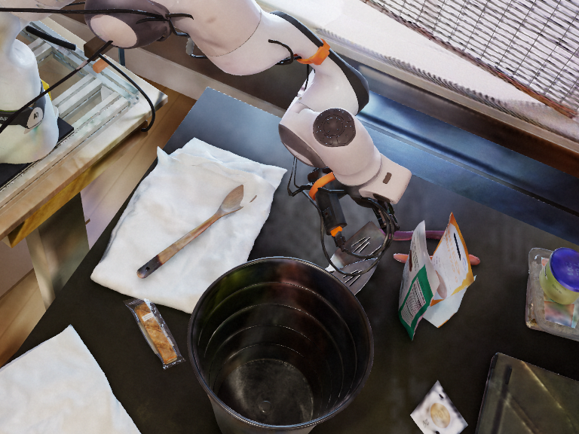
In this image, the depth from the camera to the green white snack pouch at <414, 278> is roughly 1.44 m.
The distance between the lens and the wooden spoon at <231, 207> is 1.61 m.
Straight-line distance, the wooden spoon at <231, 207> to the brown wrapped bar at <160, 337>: 0.31 m.
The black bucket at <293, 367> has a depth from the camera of 1.46 m.
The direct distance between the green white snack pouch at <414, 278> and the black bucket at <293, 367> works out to 0.27 m.
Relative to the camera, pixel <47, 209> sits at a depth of 1.64 m.
